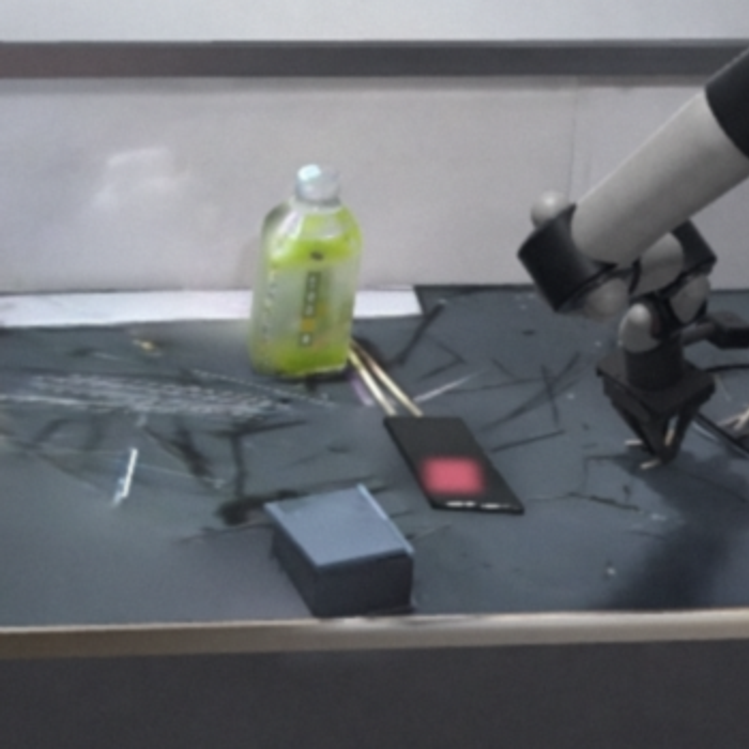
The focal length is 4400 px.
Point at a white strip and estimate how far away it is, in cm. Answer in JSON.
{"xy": [210, 307], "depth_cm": 430.8}
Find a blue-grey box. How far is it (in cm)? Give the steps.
Pixel: (339, 536)
Edges: (282, 565), (406, 540)
Size in pixels = sqrt((406 - 282)**2 + (565 - 540)**2) = 126 px
True size ~ 11.8 cm
Distance = focal length * true size / size in pixels = 4400 * 11.8 / 126 = 412.1 cm
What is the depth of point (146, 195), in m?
4.284
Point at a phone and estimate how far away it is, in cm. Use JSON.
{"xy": [435, 469], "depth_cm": 406.7}
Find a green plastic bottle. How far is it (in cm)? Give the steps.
Pixel: (326, 245)
Edges: (293, 376), (316, 201)
Size in pixels = sqrt((316 - 293)**2 + (376 - 201)**2) = 177 px
True size ~ 17.6 cm
Distance = focal length * true size / size in pixels = 4400 * 17.6 / 177 = 437.5 cm
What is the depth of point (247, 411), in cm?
414.0
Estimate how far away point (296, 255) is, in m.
4.145
